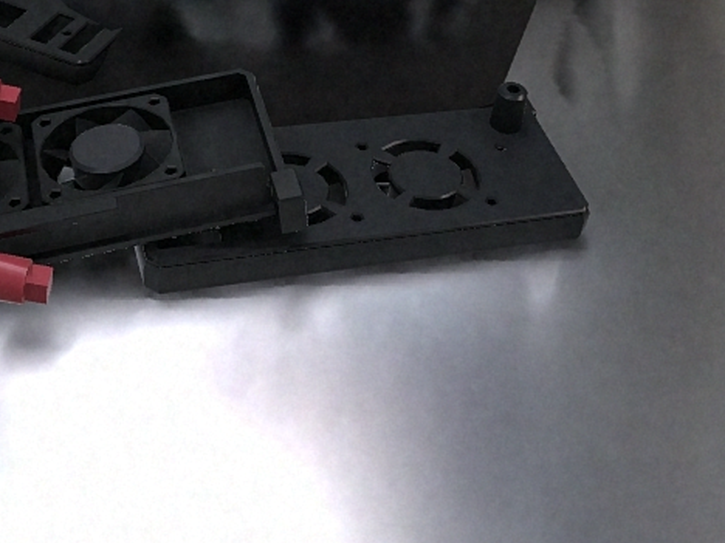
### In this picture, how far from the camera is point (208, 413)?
Close to 0.333 m.

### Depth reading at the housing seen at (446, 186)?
Close to 0.386 m.

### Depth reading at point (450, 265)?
Roughly 0.383 m.

